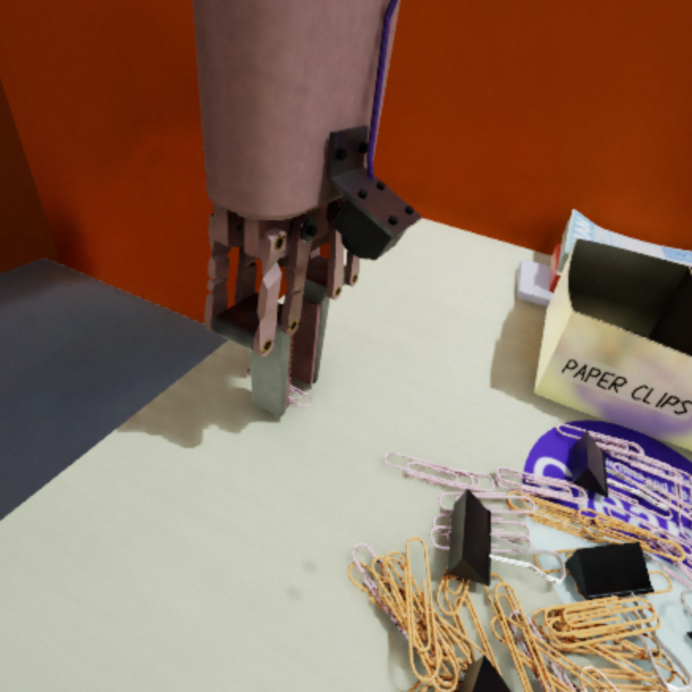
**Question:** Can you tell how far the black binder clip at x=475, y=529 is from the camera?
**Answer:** 198 millimeters.

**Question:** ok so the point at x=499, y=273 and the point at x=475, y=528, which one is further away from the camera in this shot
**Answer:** The point at x=499, y=273.

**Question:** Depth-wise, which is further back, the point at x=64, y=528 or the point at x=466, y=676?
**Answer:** The point at x=64, y=528.

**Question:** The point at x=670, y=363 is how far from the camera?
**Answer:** 229 millimeters.

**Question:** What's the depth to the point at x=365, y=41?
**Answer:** 145 millimeters.

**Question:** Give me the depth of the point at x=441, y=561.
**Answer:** 202 millimeters.

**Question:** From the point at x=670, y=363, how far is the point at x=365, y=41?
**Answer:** 227 millimeters.

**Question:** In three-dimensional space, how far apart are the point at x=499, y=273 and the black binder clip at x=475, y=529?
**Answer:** 289 millimeters.

